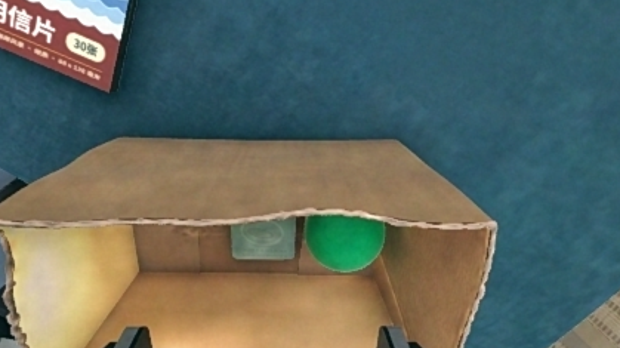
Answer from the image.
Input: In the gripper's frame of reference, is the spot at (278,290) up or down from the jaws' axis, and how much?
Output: 9.4 centimetres down
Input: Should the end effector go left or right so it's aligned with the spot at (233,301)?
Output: Left
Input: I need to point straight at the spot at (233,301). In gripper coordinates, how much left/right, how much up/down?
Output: 3.6 centimetres to the left; 9.3 centimetres down
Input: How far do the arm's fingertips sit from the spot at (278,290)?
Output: 18.3 centimetres
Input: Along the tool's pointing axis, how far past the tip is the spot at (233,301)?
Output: 14.3 centimetres
